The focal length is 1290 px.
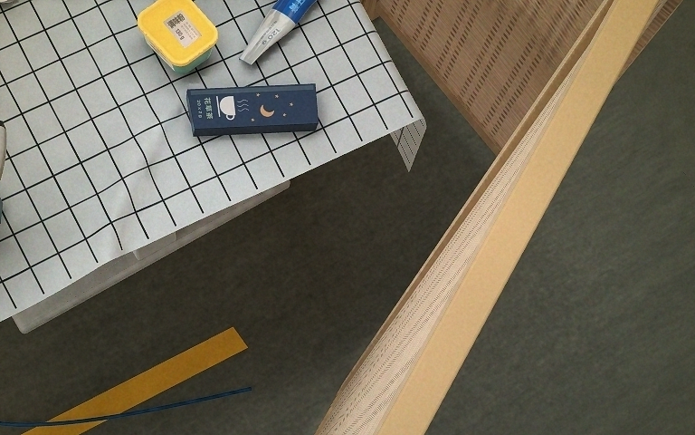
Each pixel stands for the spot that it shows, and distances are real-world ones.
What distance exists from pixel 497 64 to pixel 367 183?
0.375 m

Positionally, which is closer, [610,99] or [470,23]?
[470,23]

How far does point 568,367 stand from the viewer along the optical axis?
2387 millimetres

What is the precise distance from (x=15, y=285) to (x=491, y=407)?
104.8 centimetres

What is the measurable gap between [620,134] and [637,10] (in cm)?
191.1

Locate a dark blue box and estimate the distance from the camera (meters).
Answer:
(279, 107), 1.655 meters

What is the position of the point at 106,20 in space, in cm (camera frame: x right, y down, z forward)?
(-31.7, -25.9, 170.0)

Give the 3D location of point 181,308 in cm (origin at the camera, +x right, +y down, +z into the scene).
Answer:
(-30.2, 16.5, 235.1)

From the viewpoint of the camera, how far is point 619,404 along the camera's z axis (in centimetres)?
237.5

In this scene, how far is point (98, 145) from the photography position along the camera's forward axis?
164.7 centimetres

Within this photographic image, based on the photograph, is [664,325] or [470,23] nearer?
[470,23]

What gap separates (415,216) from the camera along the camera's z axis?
2.448 metres

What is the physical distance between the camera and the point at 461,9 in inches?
87.47

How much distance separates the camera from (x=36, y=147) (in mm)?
1641

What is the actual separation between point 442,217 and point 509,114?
10.18 inches

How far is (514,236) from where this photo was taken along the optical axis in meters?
0.625

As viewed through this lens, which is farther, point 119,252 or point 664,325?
point 664,325

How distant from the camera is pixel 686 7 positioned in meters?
2.640
